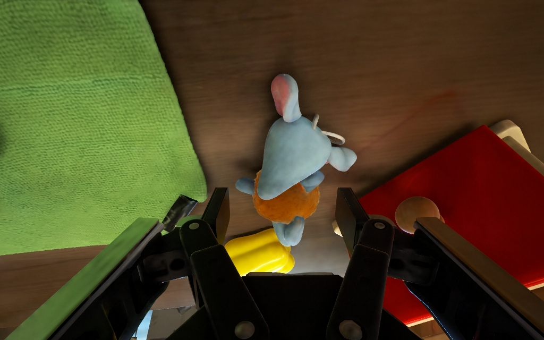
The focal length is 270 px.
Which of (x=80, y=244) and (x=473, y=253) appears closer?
(x=473, y=253)

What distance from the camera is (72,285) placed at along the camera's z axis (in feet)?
0.257

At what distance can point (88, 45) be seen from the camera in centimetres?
12.1

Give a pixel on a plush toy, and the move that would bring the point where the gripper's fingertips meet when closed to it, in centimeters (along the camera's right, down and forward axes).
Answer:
(287, 180), offset (0.2, -1.1, -2.2)

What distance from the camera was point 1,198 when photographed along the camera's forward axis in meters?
0.180

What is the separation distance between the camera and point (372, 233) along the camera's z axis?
0.108 m

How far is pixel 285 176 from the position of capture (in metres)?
0.141

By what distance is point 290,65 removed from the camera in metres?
0.138

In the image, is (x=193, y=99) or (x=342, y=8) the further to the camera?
(x=193, y=99)

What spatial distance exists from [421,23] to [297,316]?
13.9 centimetres

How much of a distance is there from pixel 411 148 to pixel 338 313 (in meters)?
0.152

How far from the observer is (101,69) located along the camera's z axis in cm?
12.8

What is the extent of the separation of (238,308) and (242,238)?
0.562 feet

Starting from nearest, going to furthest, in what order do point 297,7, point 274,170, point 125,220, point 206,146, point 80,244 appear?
point 297,7, point 274,170, point 206,146, point 125,220, point 80,244

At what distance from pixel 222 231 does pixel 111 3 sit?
0.367ft

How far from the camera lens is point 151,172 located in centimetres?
17.8

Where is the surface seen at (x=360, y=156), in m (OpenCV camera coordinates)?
(0.062, -0.009, 0.189)

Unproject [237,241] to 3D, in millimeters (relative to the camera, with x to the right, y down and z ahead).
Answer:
(-31, 63, 237)
